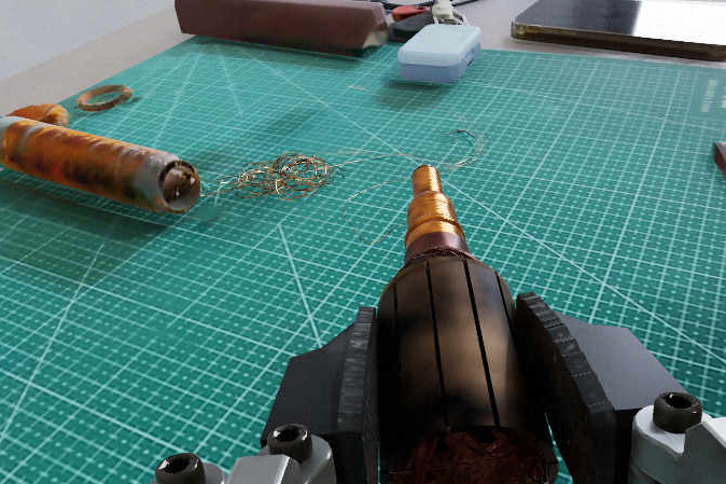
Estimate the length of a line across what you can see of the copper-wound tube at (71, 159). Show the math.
True size ~ 3.0 cm
Edge pixels: (64, 185), (79, 131)
Apparent size = sqrt((79 - 64)**2 + (185 - 131)**2) = 56 px
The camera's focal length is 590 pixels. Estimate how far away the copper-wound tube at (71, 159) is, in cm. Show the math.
Distance = focal length * true size / apparent size = 590 * 3.0 / 56 = 31.6 cm
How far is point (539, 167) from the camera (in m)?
0.30
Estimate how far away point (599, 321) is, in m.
0.22
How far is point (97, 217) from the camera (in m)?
0.30
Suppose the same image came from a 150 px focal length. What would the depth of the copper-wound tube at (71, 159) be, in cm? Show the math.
Distance = focal length * true size / apparent size = 150 * 3.0 / 56 = 8.0 cm
